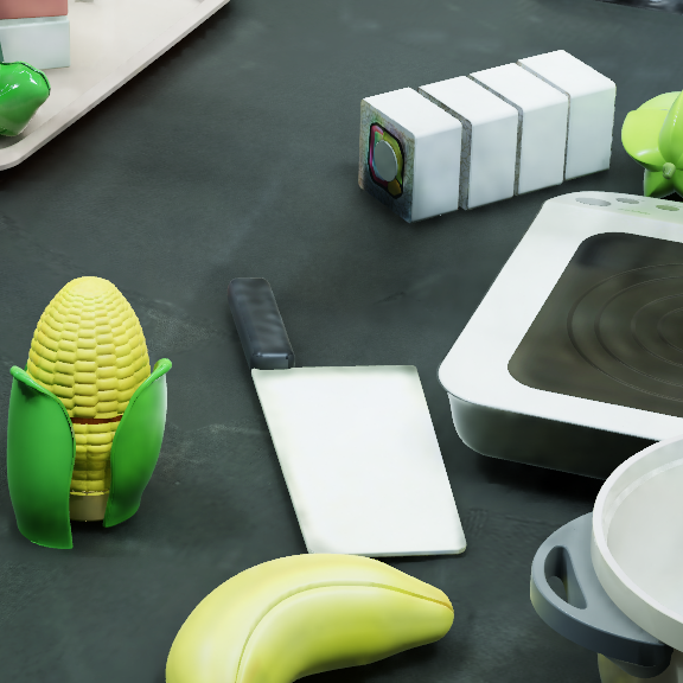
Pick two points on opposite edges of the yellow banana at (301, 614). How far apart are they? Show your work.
True span ~ 3.4 cm
Edge pixels: (287, 556), (316, 673)
Span in pixels = sqrt((316 - 287)**2 + (673 - 556)**2) = 121 px
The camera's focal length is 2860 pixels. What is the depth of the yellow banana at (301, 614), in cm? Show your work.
Depth = focal length * true span / span in pixels = 2860 * 3.4 / 121 = 80.4 cm
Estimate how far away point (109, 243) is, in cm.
105.4
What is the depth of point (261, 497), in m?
0.91
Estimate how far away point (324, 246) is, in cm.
105.6
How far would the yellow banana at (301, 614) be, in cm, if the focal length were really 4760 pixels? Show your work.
Depth = focal length * true span / span in pixels = 4760 * 3.4 / 121 = 133.8 cm
